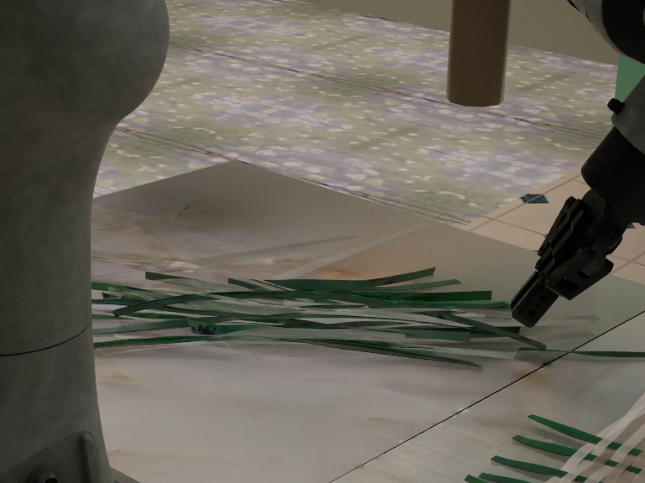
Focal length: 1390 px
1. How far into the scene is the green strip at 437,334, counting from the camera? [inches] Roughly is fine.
~47 inches
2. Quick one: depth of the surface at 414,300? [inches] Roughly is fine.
~51 inches
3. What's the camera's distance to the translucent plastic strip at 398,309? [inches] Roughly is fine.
~46 inches
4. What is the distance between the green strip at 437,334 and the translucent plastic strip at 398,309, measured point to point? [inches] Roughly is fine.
~2 inches
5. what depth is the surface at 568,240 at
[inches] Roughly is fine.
~43 inches
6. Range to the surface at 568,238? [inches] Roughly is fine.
~43 inches
